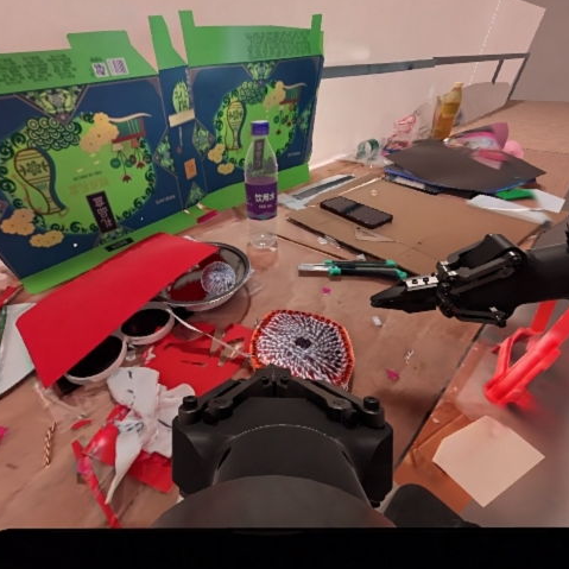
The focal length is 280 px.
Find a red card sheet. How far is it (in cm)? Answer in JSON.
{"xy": [112, 299], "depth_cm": 40.3}
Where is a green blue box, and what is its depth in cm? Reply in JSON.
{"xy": [96, 156], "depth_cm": 50.2}
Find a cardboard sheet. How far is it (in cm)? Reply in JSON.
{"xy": [419, 216], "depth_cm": 64.2}
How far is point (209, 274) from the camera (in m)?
0.418
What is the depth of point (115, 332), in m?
0.381
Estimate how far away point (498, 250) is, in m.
0.237
